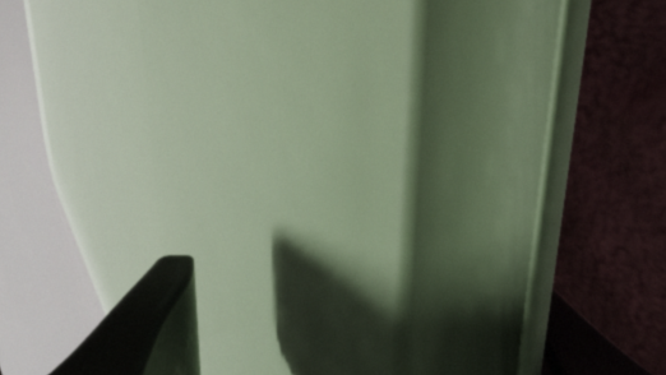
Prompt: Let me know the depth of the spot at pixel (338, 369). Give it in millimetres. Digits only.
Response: 126

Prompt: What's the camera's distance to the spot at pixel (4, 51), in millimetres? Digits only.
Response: 553

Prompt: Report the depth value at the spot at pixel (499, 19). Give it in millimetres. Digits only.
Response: 89

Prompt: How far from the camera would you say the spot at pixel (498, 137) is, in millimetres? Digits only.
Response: 95

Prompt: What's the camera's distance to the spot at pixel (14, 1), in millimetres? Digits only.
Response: 512

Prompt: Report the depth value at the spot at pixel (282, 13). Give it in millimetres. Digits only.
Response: 121

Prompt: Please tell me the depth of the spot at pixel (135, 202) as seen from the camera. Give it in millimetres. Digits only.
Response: 247

